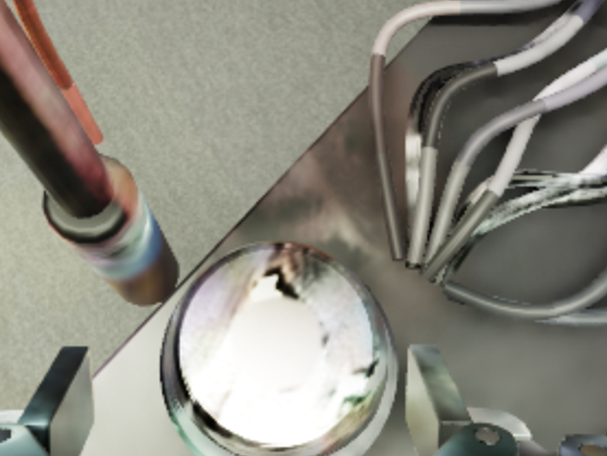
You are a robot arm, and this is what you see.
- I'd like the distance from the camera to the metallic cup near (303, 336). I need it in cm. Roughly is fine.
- It's roughly 21 cm from the lens.
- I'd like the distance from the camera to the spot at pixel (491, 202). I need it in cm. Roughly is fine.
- It's roughly 26 cm from the lens.
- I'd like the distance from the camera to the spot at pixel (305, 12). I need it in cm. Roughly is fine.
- It's roughly 134 cm from the lens.
